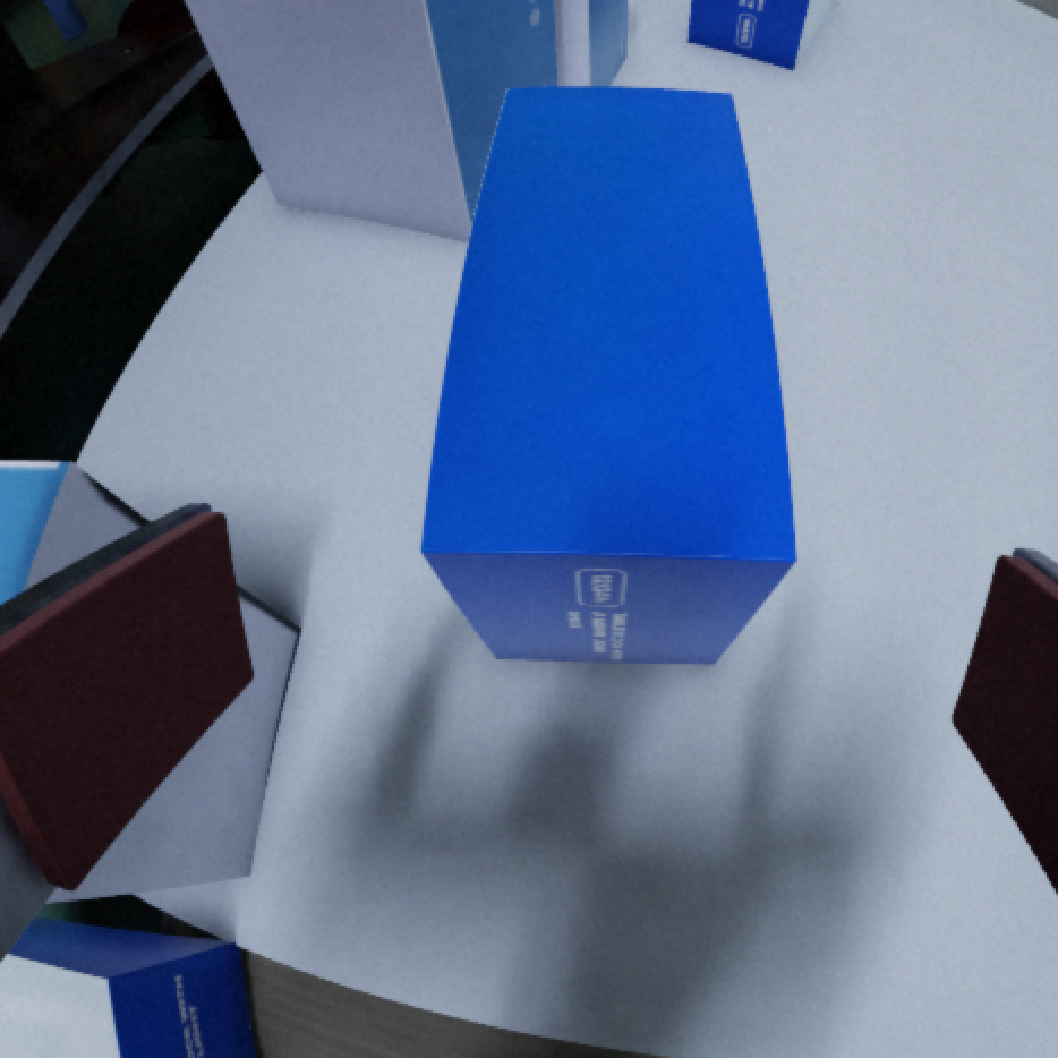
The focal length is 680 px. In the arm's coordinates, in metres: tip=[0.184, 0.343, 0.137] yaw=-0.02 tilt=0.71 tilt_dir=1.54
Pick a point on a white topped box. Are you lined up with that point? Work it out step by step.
White topped box: pixel (347, 39)
Spot straight below the gripper: (601, 736)
Gap right in the image ≈ -0.106 m
Gap up in the image ≈ 0.220 m
Image right, in the arm's axes = (cos(yaw), sin(yaw)) = (cos(-0.02), sin(-0.02)) = (1.000, -0.020)
Image up, in the arm's axes = (-sin(yaw), cos(yaw)) = (0.020, 1.000)
Move = gap right · image right + gap up · image up = -0.106 · (1.000, -0.020) + 0.220 · (0.020, 1.000) = (-0.102, 0.222) m
Goal = tip + move = (0.184, 0.343) + (-0.102, 0.222) = (0.082, 0.565) m
Length of the move = √((-0.102)² + 0.222²) = 0.244 m
Lined up (within 0.02 m)? 0.244 ≥ 0.02, so no
